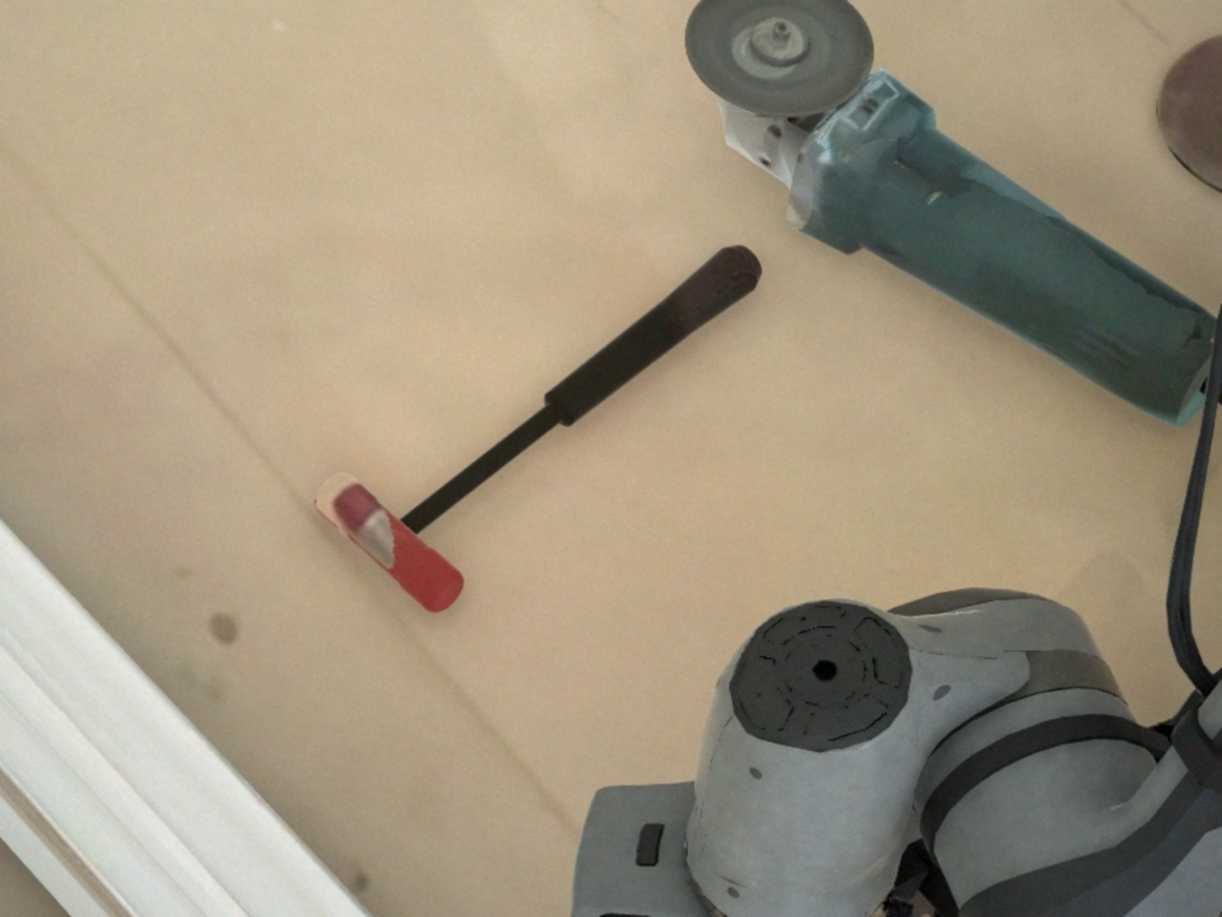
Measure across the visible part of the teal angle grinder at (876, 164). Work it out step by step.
Physical size ~ 34.8 cm
Opposite edges: (694, 8), (1181, 426)
Size in pixels = sqrt((1181 - 694)**2 + (426 - 8)**2) = 642 px
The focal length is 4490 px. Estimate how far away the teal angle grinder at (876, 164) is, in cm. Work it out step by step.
Distance = focal length * physical size / size in pixels = 4490 * 34.8 / 642 = 243.4 cm
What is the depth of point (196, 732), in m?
2.17
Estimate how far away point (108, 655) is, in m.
2.20
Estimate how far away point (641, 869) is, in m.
1.85
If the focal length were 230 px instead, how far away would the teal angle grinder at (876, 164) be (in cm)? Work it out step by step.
Distance = focal length * physical size / size in pixels = 230 * 34.8 / 642 = 12.5 cm
